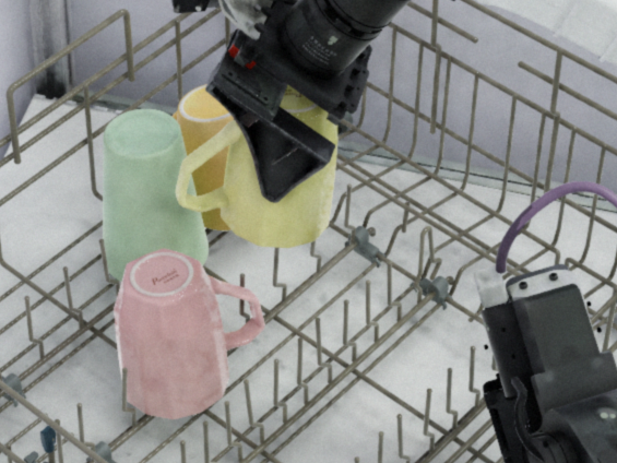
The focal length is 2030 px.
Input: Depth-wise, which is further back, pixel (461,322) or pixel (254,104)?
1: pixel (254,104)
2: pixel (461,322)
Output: 2
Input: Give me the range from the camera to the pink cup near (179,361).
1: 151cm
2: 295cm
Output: 1
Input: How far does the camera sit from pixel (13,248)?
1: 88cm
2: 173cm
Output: 2
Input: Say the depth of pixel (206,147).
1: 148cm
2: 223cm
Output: 1
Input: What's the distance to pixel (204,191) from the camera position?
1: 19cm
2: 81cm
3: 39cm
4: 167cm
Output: 4
